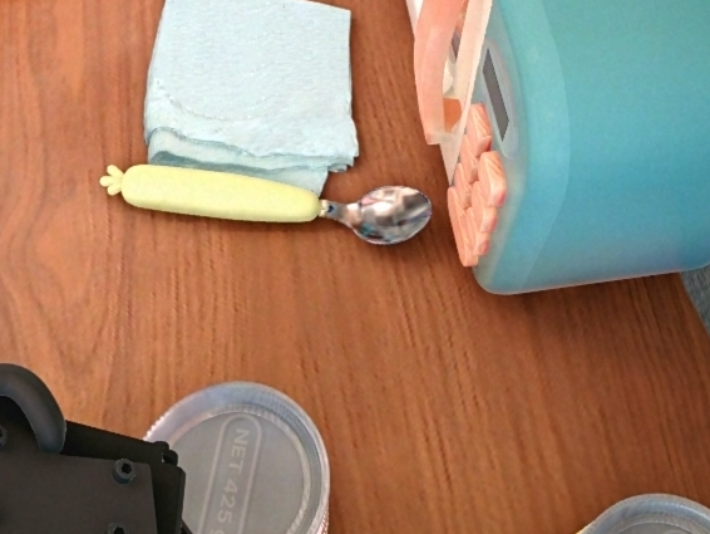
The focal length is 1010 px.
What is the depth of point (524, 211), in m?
0.347
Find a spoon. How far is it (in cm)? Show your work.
Location: (270, 200)
Edges: (108, 190), (429, 218)
Size in pixels = √((429 - 108)² + (218 - 190)²) = 322 px
True size ≈ 14.9 cm
Depth = focal length · true size / size in pixels = 1010 · 14.9 / 322 = 46.7 cm
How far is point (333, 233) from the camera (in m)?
0.464
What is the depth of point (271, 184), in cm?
46.1
